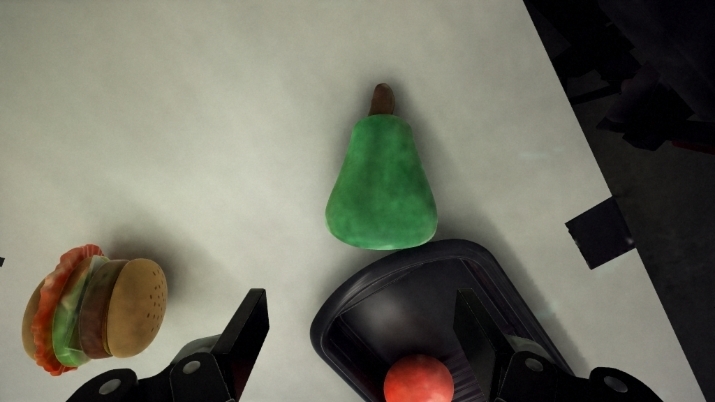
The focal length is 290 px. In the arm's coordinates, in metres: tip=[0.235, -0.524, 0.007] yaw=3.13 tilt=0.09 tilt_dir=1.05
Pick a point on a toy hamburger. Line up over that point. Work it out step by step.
Toy hamburger: pixel (86, 284)
Spot straight below the gripper: (364, 222)
Error right in the image ≈ -0.180 m
Error up in the image ≈ -0.025 m
Image right, in the arm's axes = (cos(yaw), sin(yaw)) = (cos(3.13), sin(3.13)) = (-1.000, 0.012)
Image up, in the arm's axes = (-sin(yaw), cos(yaw)) = (-0.012, -1.000)
Move = error right × image right + error up × image up = -0.180 × (-1.000, 0.012) + (-0.025) × (-0.012, -1.000) = (0.180, 0.023) m
New position = tip + move = (0.235, -0.524) + (0.180, 0.023) = (0.415, -0.501) m
Distance to move = √(0.180² + 0.023²) = 0.181 m
Lined up before the move (within 0.02 m)? 0.181 ≥ 0.02, so no
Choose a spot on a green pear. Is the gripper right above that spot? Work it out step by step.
Green pear: pixel (385, 178)
Spot straight below the gripper: (364, 222)
Error right in the image ≈ 0.012 m
Error up in the image ≈ 0.048 m
Image right, in the arm's axes = (cos(yaw), sin(yaw)) = (cos(3.13), sin(3.13)) = (-1.000, 0.012)
Image up, in the arm's axes = (-sin(yaw), cos(yaw)) = (-0.012, -1.000)
Move = error right × image right + error up × image up = 0.012 × (-1.000, 0.012) + 0.048 × (-0.012, -1.000) = (-0.013, -0.048) m
New position = tip + move = (0.235, -0.524) + (-0.013, -0.048) = (0.222, -0.572) m
Distance to move = √((-0.013)² + (-0.048)²) = 0.050 m
Lined up (within 0.02 m)? 0.050 ≥ 0.02, so no
